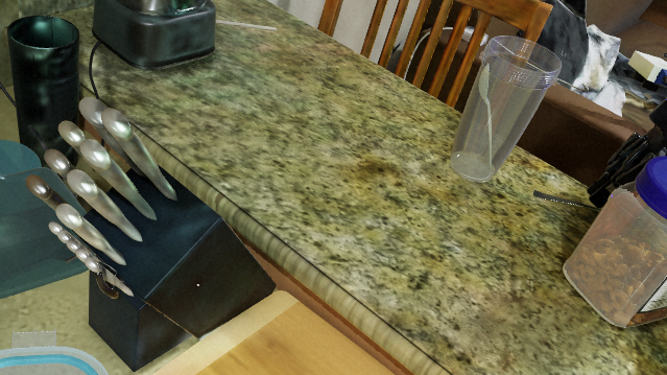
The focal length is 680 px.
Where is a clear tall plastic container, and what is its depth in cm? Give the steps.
Position in the image: (492, 111)
Edge pixels: (470, 90), (526, 127)
Apparent size = √((526 - 470)² + (127 - 90)²) = 67 px
Real size ≈ 9.0 cm
Distance = focal length · real size / apparent size = 680 · 9.0 / 67 = 91.3 cm
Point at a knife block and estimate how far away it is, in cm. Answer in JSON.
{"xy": [135, 233], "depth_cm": 67.8}
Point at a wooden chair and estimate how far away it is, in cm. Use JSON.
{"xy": [531, 17], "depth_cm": 139.3}
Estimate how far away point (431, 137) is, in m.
1.060
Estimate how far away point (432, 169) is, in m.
0.994
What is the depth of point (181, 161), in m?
0.904
